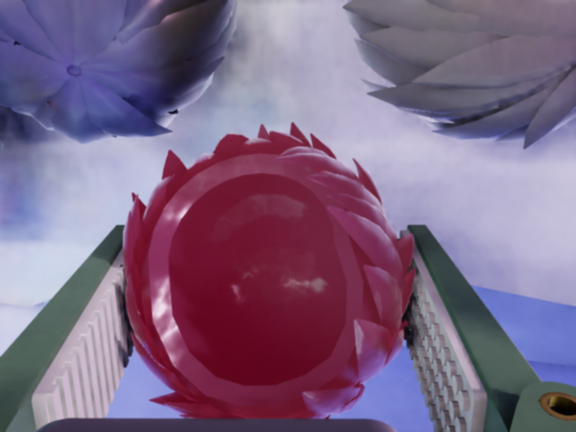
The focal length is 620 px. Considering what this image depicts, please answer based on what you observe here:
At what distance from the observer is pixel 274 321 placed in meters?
0.169

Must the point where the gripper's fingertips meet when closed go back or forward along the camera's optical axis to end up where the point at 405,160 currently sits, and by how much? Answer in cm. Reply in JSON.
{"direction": "forward", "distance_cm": 3.4}

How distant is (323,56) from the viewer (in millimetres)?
188

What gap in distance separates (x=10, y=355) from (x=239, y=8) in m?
0.123

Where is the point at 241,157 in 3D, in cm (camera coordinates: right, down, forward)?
(-1.0, -1.3, 14.1)

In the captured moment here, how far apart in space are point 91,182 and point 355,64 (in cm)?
10.0

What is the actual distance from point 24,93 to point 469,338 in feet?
0.342

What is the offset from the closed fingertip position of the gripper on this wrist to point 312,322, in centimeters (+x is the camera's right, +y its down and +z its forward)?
(1.1, 1.7, 0.2)

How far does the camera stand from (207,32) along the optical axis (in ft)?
0.457

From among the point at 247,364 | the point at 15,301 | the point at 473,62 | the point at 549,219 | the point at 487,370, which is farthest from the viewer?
the point at 15,301

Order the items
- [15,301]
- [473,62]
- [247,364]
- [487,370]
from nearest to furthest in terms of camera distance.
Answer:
[487,370] < [473,62] < [247,364] < [15,301]

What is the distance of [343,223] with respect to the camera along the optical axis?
0.381ft

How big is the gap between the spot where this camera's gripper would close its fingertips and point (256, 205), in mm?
15

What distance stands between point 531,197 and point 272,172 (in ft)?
0.329

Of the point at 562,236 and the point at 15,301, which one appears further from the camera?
the point at 15,301

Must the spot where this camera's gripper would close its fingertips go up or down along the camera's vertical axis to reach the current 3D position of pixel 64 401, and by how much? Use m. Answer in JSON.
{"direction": "down", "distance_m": 0.018}

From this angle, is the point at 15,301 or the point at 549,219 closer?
the point at 549,219

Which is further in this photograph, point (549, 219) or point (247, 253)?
point (549, 219)

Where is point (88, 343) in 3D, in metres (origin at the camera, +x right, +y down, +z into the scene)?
(-0.036, 0.023, 0.111)

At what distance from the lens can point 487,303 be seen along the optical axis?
219 millimetres

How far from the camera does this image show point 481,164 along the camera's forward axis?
19.6 cm

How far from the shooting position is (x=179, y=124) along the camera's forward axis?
20.3 centimetres

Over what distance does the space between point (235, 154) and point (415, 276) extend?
0.051 m

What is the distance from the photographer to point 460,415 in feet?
0.333

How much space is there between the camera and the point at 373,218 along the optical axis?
0.128m

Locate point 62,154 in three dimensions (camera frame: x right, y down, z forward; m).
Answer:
(-0.078, -0.021, 0.214)

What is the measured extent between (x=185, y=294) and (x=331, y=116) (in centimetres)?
7.5
